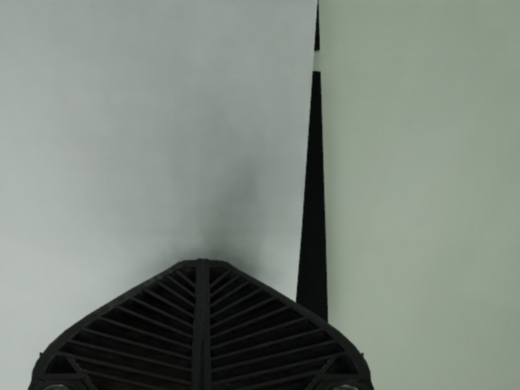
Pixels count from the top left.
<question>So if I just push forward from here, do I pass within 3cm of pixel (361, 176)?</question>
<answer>no</answer>
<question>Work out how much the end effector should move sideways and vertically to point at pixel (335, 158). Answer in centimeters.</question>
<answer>4.0cm to the right and 0.4cm up</answer>
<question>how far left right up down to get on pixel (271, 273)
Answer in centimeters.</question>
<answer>0.9cm to the right and 0.6cm up</answer>
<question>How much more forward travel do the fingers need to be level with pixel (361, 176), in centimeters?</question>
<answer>10.3cm</answer>
